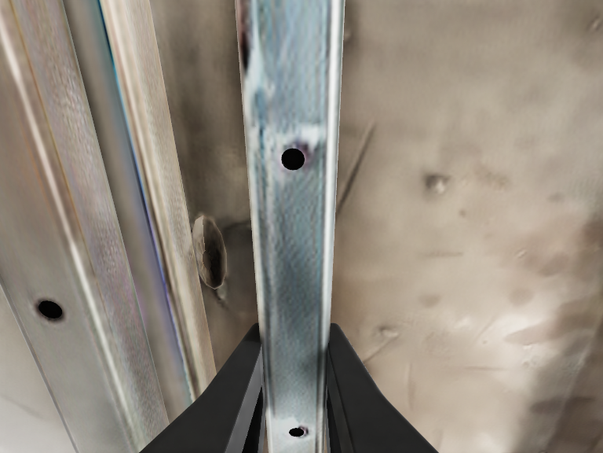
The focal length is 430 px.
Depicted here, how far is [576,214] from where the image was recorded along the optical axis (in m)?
0.102

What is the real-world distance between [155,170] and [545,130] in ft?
0.263

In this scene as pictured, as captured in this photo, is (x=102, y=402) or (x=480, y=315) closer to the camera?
(x=102, y=402)

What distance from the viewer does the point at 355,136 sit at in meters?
0.094

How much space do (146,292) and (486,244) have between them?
3.15 inches

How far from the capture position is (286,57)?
62mm

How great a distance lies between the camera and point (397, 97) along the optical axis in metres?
0.090

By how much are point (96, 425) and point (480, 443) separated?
123 mm

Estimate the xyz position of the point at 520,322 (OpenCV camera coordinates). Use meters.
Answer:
(0.060, 0.026, 0.119)

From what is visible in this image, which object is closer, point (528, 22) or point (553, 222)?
point (528, 22)

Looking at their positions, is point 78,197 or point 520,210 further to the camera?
point 520,210

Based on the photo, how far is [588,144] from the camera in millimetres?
93

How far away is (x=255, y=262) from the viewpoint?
3.27 inches

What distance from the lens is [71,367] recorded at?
7.9 cm

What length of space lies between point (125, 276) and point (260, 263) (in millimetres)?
26

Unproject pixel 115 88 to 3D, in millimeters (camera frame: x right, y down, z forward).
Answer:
(-29, -22, 68)

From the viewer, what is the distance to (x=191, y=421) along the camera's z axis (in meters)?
0.067
